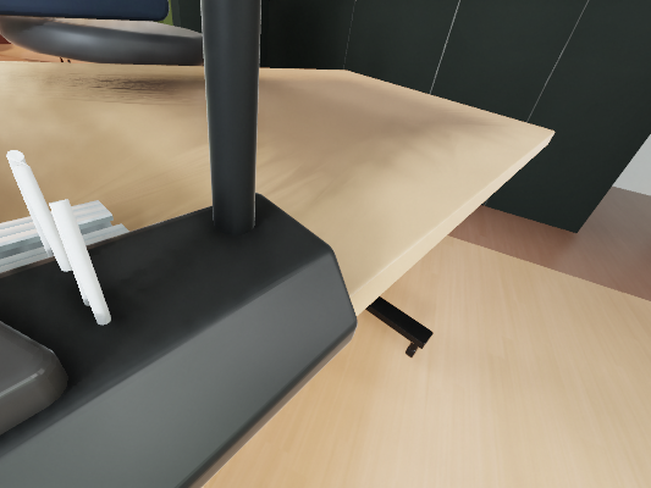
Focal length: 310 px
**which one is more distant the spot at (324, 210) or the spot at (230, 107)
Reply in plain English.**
Between the spot at (324, 210) and the spot at (230, 107), the more distant from the lens is the spot at (324, 210).

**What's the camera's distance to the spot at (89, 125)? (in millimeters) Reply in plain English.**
The range from the camera to the spot at (89, 125) is 307 mm.

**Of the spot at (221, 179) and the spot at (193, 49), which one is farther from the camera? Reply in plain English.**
Given the spot at (193, 49) and the spot at (221, 179), the farther one from the lens is the spot at (193, 49).

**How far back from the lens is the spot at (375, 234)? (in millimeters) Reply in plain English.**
Seen from the camera, the spot at (375, 234) lies at a depth of 230 mm.

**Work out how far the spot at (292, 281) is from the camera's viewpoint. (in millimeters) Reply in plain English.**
From the viewpoint of this photo, the spot at (292, 281) is 113 mm away.

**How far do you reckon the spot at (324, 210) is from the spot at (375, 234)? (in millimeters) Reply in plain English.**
Between the spot at (324, 210) and the spot at (375, 234), the distance is 46 mm.

